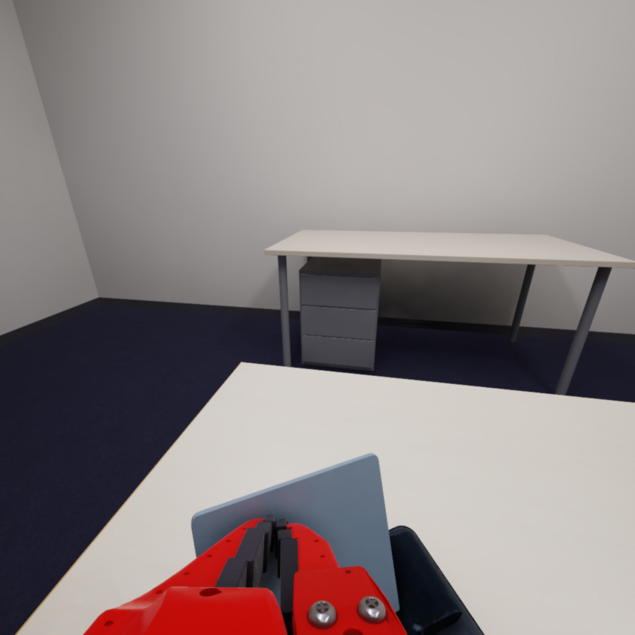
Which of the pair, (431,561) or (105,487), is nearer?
(431,561)

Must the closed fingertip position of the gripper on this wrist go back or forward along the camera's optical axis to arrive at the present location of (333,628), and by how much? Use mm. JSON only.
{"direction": "back", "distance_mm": 78}

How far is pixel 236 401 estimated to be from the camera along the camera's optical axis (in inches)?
17.80

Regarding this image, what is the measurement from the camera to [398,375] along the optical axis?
1.82m

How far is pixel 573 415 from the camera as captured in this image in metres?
0.42

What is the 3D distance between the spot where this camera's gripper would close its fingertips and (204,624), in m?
0.09

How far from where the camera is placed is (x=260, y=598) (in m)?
0.06

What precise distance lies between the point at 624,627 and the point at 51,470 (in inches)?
64.76

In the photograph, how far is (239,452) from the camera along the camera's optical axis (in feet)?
1.20

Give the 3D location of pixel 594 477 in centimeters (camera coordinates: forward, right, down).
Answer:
(33.1, 29.5, 17.1)

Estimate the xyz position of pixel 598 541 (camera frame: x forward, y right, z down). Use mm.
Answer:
(272, 245, 196)

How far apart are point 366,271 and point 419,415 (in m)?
1.25

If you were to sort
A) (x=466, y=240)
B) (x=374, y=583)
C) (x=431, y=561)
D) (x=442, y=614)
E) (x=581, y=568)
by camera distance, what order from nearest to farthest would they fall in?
(x=374, y=583) < (x=442, y=614) < (x=431, y=561) < (x=581, y=568) < (x=466, y=240)

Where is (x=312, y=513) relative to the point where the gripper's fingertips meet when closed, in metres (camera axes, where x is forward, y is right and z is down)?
(0.005, -0.001, -0.001)

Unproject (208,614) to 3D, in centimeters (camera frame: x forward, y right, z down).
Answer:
(5.9, -2.1, 5.6)

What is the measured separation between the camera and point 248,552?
0.326 ft

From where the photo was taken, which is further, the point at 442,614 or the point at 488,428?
the point at 488,428

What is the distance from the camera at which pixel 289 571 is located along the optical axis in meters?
0.10

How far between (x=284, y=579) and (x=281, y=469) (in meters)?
0.27

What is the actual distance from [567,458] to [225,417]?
416mm

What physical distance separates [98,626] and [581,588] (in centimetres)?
33.7

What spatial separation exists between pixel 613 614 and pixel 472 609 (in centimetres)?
10.1

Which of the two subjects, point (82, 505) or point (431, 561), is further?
point (82, 505)

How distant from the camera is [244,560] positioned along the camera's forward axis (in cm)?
9.5

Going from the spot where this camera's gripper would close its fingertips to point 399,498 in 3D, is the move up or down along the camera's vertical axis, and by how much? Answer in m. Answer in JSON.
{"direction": "down", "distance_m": 0.091}

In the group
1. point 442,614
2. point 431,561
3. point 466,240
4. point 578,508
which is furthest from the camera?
point 466,240

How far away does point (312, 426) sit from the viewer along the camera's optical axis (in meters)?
0.40
